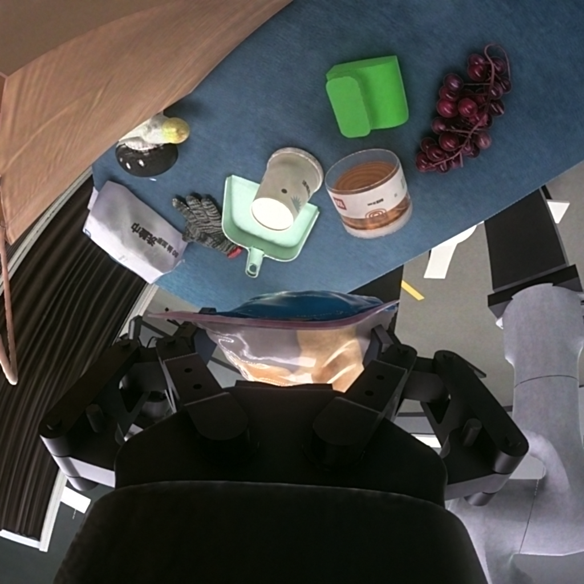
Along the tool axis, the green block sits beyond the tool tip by ten centimetres.
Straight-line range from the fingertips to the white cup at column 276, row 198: seventeen centimetres.
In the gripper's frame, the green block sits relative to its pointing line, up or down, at seventeen centimetres up.
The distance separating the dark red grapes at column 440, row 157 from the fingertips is twenty-two centimetres.
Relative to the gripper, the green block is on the right.
